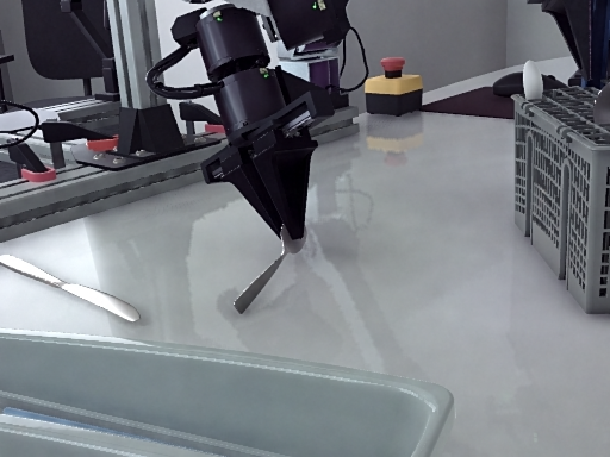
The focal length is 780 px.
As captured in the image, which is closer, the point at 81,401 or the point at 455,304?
the point at 81,401

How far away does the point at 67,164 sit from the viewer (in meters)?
1.027

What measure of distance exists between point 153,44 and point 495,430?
638 millimetres

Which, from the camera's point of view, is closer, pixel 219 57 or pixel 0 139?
pixel 219 57

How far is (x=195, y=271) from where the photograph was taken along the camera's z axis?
0.664 meters

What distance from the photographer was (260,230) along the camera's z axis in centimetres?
75.9

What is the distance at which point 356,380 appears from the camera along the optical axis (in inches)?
14.16

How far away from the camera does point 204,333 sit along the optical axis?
1.802 feet

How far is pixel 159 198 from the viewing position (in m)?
0.892

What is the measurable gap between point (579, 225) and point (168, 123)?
529mm

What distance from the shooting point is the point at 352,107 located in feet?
3.754

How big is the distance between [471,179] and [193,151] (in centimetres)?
33.0

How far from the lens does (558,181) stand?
58.4cm

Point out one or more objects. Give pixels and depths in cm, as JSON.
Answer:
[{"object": "silver knife", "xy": [16, 264], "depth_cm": 69.3}, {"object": "white plastic spoon", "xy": [534, 85], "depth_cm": 66.3}, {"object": "stop button", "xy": [387, 98], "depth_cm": 125.4}, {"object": "silver teaspoon", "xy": [241, 300], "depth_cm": 57.7}]

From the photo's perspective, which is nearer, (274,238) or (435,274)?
(435,274)

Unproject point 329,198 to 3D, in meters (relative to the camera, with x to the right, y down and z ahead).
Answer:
(0.027, -0.033, 0.847)

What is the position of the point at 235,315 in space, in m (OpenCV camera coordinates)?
(-0.052, 0.065, 0.574)

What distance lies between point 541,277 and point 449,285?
7.2 cm
